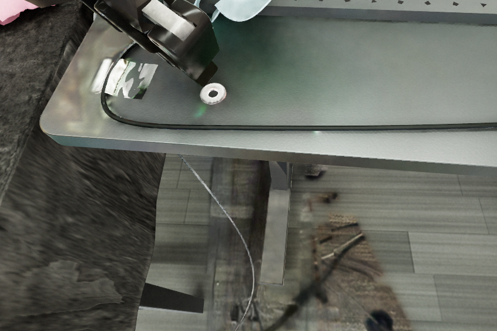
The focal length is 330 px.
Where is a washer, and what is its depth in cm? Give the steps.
Location: (205, 100)
Endpoints: (201, 98), (225, 89)
Apparent size = sqrt((225 - 201)^2 + (98 - 89)^2) = 26 px
Physical size: about 2.2 cm
Distance = focal length * physical size / apparent size = 330 * 2.2 / 26 = 27.9 cm
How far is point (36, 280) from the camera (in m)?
0.303
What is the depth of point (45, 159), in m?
0.322
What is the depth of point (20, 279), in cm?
28.6
